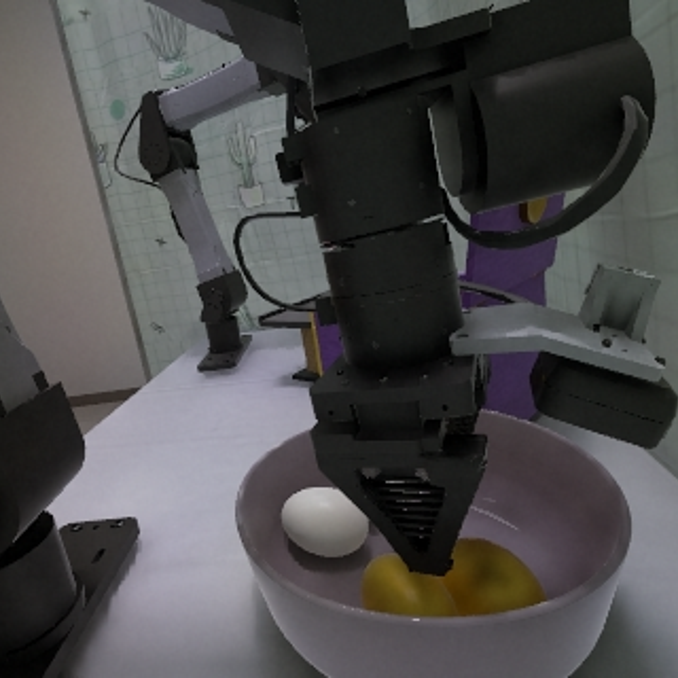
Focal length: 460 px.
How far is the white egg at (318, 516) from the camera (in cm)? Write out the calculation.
True size ≈ 5.1 cm
Edge pixels: (295, 493), (352, 550)
Apparent size = √((352 − 295)² + (550 − 493)²) = 81 px
Depth = focal length × true size / apparent size = 460 × 5.1 / 81 = 29.0 cm
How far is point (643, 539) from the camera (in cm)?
29.0
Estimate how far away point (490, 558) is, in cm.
23.1
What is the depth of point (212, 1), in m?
0.174
